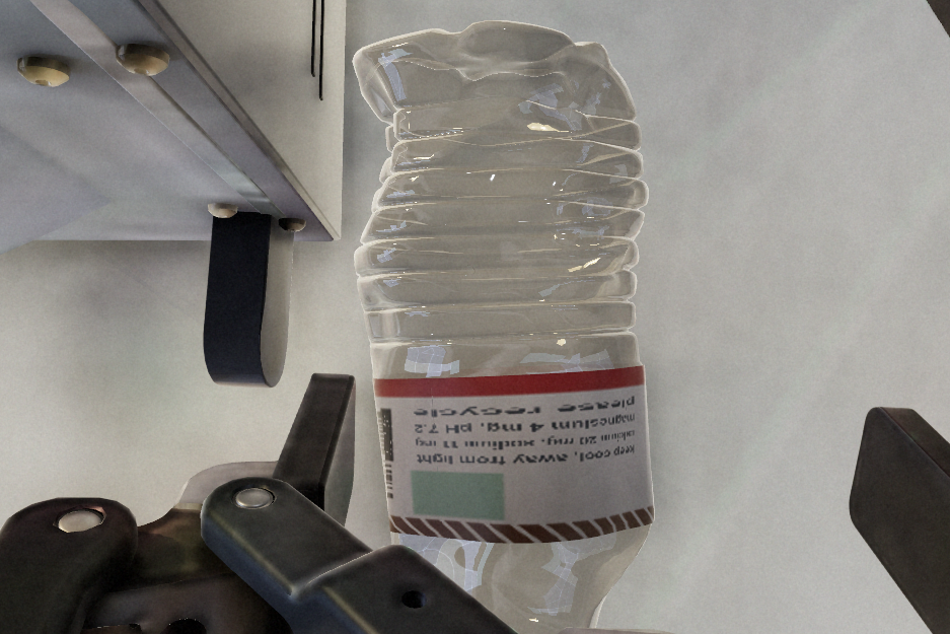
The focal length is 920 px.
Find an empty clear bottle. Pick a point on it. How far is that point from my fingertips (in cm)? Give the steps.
Where the fingertips would meet: at (594, 411), depth ≈ 17.0 cm
Empty clear bottle: at (468, 303), depth ≈ 22.5 cm
Forward = object depth − fingertip depth = 22.5 − 17.0 = 5.5 cm
Right of the fingertips ≈ -2.3 cm
Down from the fingertips ≈ -1.9 cm
Distance = √(forward² + right² + down²) = √(5.5² + (-2.3)² + (-1.9)²) = 6.3 cm
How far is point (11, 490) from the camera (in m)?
0.275
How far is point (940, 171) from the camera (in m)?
0.286
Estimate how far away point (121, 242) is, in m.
0.284
